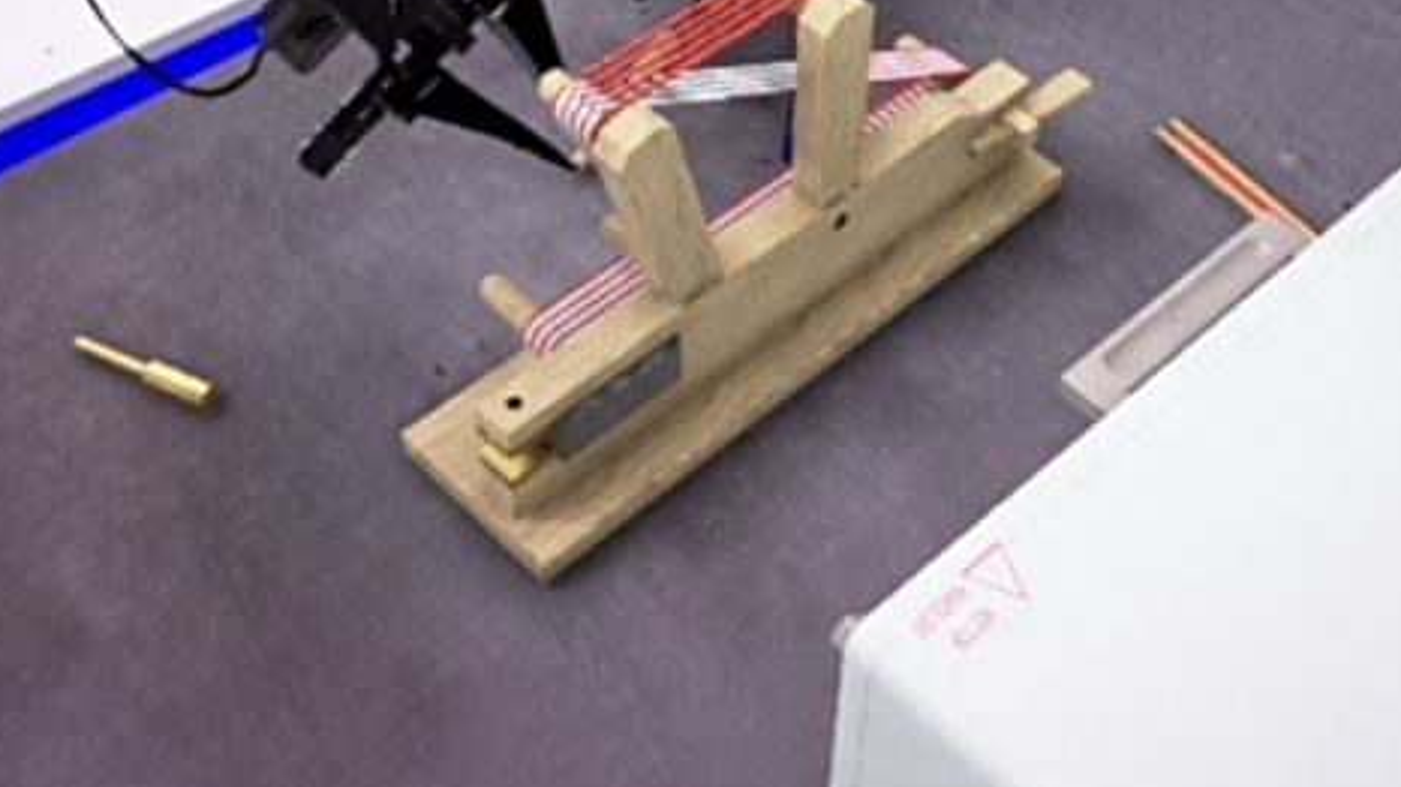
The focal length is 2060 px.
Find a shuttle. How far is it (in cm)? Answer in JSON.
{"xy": [1249, 199], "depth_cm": 110.4}
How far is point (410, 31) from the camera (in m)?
0.91
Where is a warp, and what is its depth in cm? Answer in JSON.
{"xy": [590, 124], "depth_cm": 85.4}
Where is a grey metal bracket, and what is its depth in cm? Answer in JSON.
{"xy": [575, 437], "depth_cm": 90.3}
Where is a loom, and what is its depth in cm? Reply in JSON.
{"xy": [750, 340], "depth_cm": 99.0}
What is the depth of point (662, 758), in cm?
85.6
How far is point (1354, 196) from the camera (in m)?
1.12
